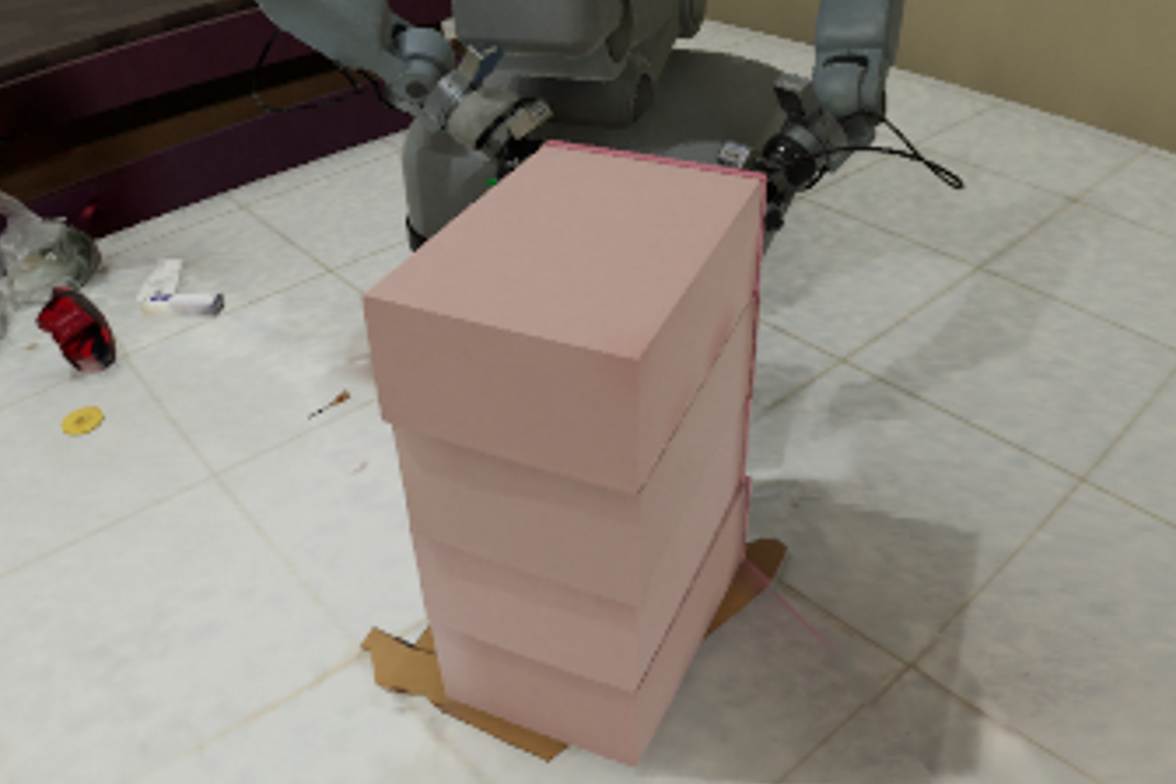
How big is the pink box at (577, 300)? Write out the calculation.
Real size ≈ 25.1 cm
Opposite edges: (413, 253), (723, 342)
Apparent size = √((723 - 413)² + (342 - 253)²) = 323 px
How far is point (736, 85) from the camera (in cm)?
164.8
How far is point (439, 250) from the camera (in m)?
0.750
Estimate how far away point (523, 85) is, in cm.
152.6
